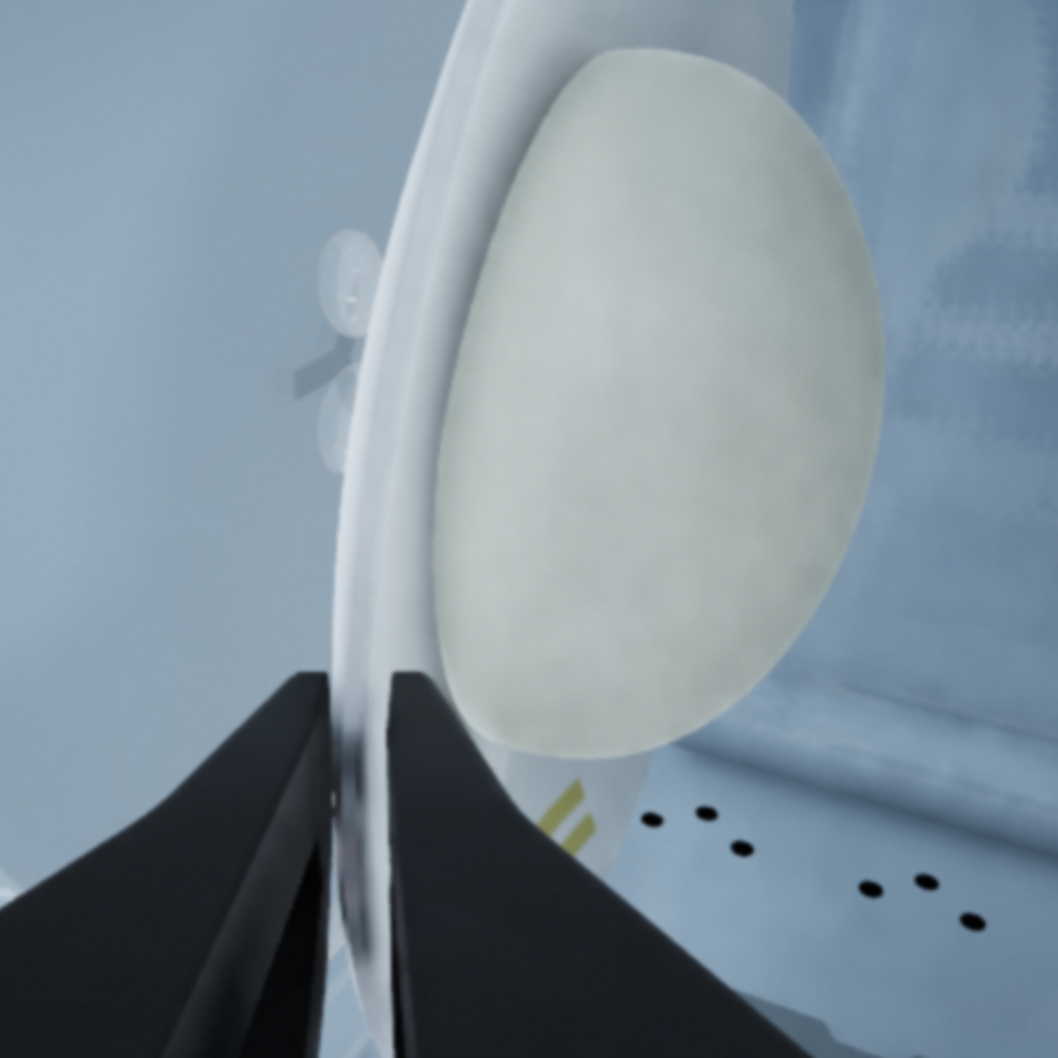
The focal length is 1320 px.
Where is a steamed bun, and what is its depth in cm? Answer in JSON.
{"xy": [612, 403], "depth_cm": 12.7}
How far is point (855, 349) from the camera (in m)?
0.14
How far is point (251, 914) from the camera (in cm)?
7.2
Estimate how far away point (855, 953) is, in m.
0.28
